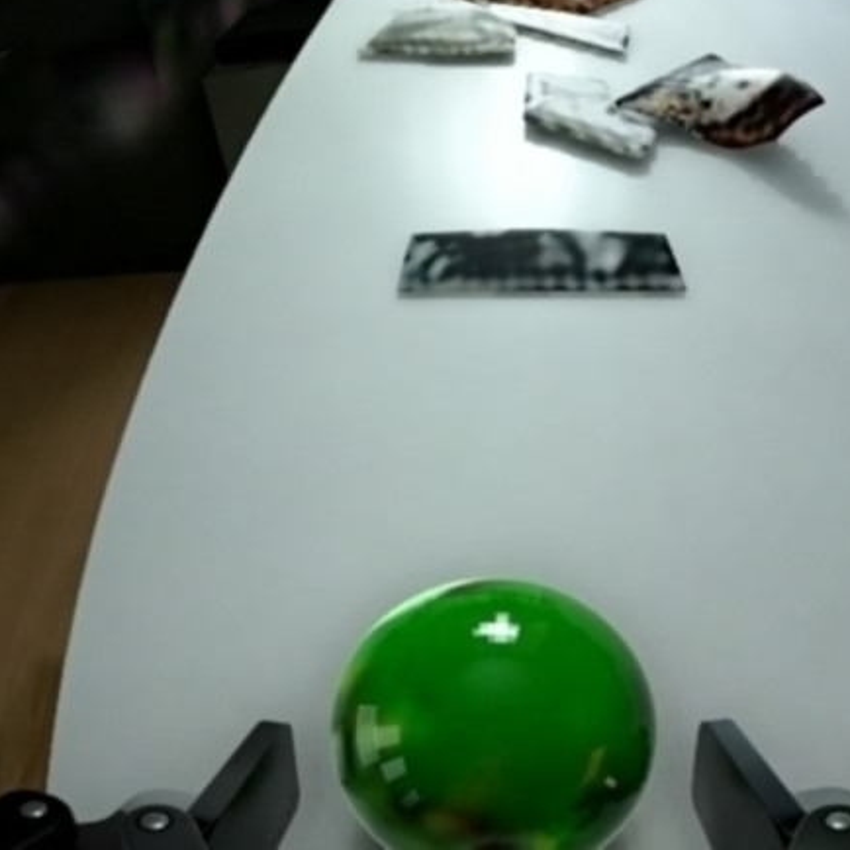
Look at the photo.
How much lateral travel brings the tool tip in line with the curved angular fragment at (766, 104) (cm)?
14.5 to the right
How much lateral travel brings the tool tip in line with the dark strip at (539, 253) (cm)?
1.7 to the right
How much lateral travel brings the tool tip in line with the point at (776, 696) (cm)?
7.4 to the right
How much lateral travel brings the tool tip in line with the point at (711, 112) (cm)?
11.9 to the right
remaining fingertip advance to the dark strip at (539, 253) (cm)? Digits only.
12.0
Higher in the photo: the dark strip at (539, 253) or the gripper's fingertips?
the dark strip at (539, 253)
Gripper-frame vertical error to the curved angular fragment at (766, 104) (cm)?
23.6 up
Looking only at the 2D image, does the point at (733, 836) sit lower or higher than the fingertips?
lower
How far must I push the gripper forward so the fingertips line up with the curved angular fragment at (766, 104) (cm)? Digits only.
16.1
